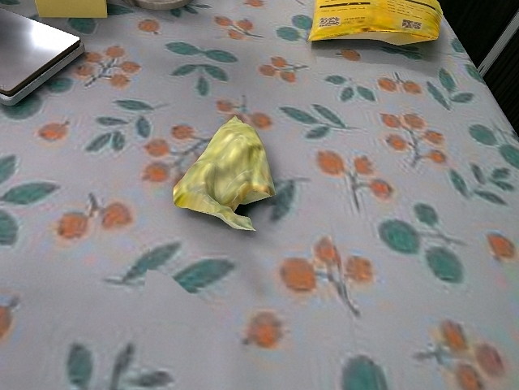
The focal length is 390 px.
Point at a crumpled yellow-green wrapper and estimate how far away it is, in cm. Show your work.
Pixel: (218, 192)
Endpoints: (199, 156), (263, 198)
Size in the image = √((263 − 199)² + (198 − 156)²) = 77 px
Real size ≈ 6.0 cm
Depth = focal length × real size ÷ size in the image = 390 × 6.0 ÷ 77 = 30.4 cm
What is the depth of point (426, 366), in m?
0.261
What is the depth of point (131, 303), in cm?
25.5
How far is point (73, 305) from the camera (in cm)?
24.9
